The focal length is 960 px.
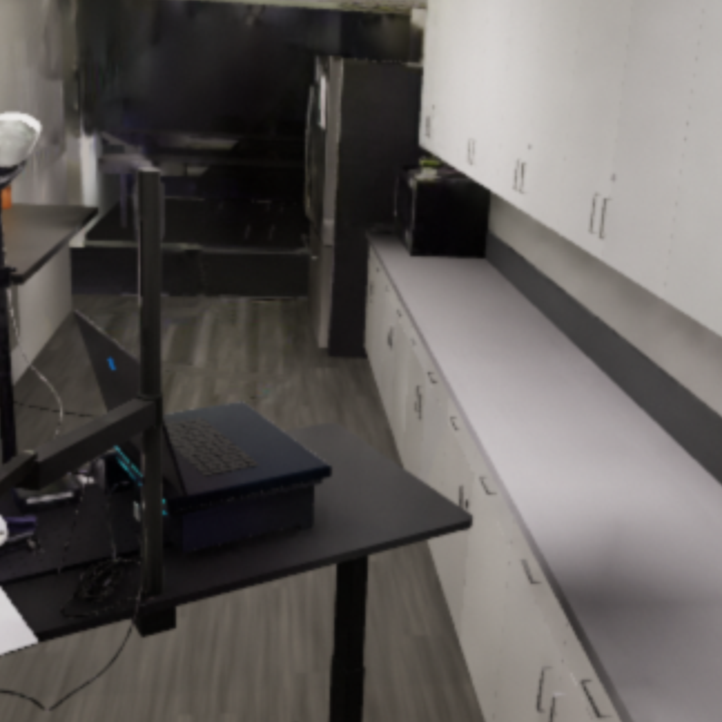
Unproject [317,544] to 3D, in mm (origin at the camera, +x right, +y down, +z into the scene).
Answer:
(-81, 349, 1823)

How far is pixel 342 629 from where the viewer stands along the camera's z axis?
7.383 feet

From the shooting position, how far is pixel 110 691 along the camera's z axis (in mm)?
2980

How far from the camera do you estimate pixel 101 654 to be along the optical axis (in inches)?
124.46

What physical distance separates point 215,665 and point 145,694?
9.53 inches

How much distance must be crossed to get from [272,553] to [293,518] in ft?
0.300

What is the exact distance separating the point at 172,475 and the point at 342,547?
1.142 ft

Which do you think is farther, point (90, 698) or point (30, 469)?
point (90, 698)

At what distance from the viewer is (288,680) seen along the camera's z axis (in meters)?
3.060

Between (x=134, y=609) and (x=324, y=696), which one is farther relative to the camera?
(x=324, y=696)

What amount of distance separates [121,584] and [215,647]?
1653 millimetres

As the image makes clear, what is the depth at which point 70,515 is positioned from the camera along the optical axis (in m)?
1.867

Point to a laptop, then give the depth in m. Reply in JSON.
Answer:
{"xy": [235, 437], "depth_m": 1.968}

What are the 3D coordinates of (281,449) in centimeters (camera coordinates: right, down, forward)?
(-15.7, 17.7, 192.2)

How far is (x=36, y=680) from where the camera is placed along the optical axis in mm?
3020

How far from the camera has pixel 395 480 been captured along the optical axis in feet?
6.942

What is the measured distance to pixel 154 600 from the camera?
5.321 feet
